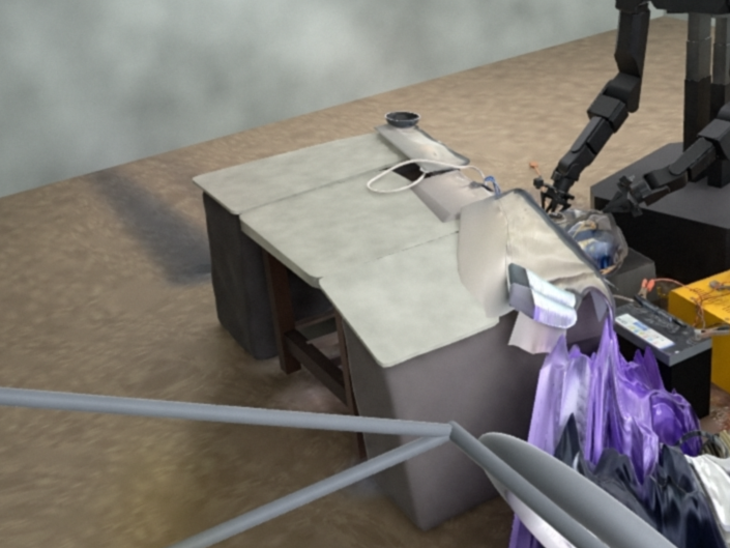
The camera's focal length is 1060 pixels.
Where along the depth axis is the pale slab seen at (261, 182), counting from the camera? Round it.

Roughly 3.1 meters from the viewpoint.

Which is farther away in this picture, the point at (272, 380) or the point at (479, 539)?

It's the point at (272, 380).

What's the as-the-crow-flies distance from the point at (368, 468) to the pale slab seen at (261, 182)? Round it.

That's roughly 1.5 meters.

